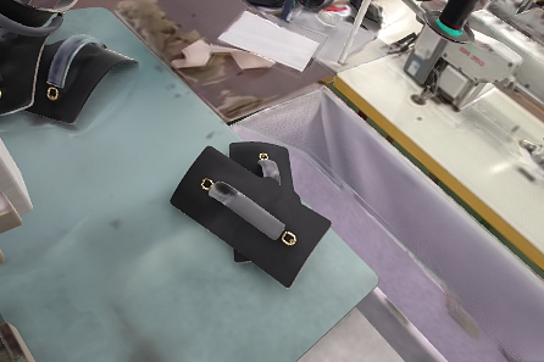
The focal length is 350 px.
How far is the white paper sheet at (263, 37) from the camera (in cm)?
96.1
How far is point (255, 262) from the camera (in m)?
0.56
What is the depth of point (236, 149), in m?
0.68
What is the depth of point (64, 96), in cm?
63.5
